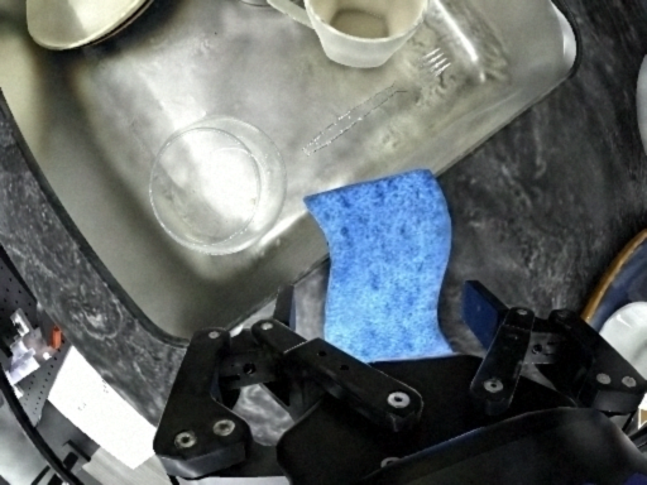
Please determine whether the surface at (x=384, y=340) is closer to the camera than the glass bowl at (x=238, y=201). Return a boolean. true
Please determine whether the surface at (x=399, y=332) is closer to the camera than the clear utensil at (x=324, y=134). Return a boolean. true
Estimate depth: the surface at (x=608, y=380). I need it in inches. 2.5 in
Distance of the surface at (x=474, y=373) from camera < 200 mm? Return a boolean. true
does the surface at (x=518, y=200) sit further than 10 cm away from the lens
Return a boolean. true
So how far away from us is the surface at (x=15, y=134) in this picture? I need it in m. 0.172 m
